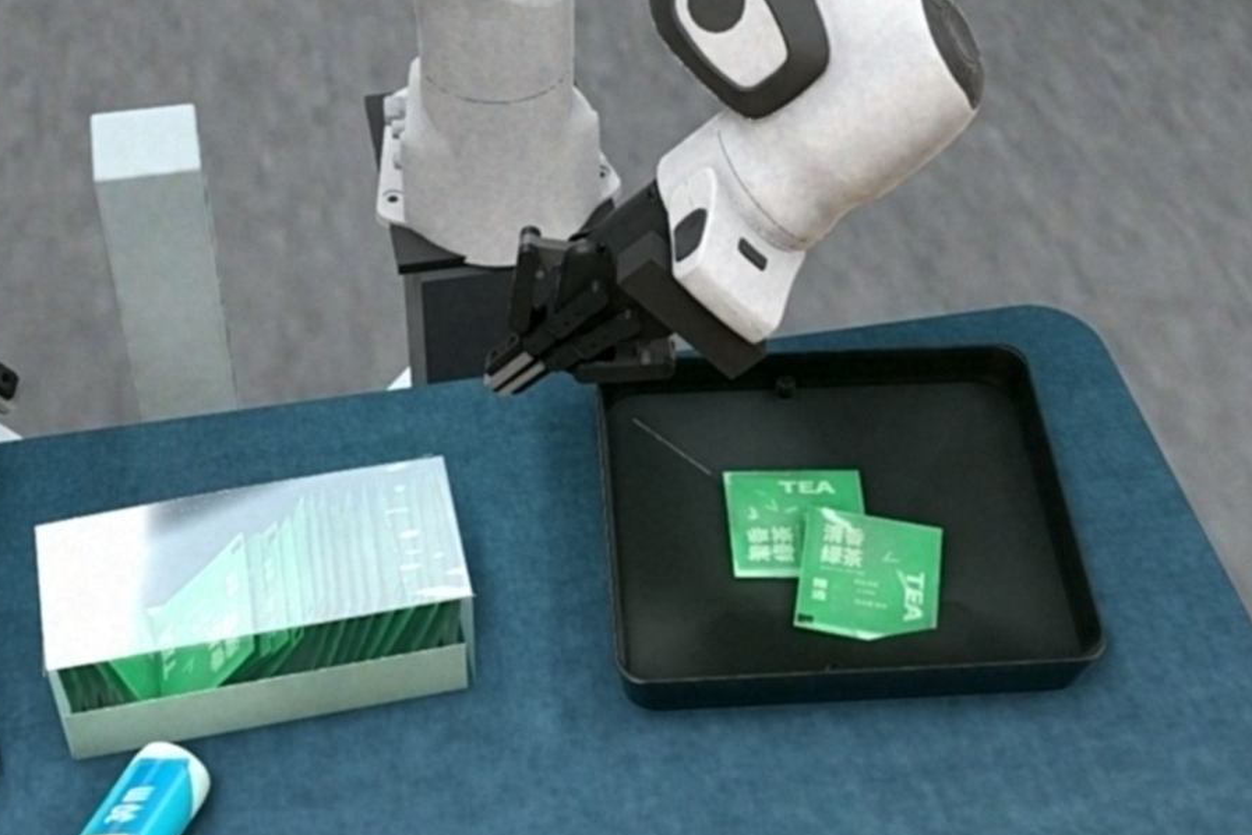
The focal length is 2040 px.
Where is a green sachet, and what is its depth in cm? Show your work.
Location: (898, 588)
Edges: (801, 567), (937, 584)
Size in the image = √((937 - 801)² + (584 - 567)²) = 137 px
Physical size ≈ 8.8 cm
Distance = focal length × physical size / size in the image = 2040 × 8.8 / 137 = 131.0 cm
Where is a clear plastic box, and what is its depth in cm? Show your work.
Location: (207, 556)
Edges: (43, 645), (465, 567)
Size in the image = √((465 - 43)² + (645 - 567)²) = 429 px
Physical size ≈ 24.1 cm
Distance = focal length × physical size / size in the image = 2040 × 24.1 / 429 = 114.6 cm
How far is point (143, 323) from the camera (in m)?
1.631
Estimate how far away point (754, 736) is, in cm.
122.4
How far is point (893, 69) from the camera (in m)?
1.031
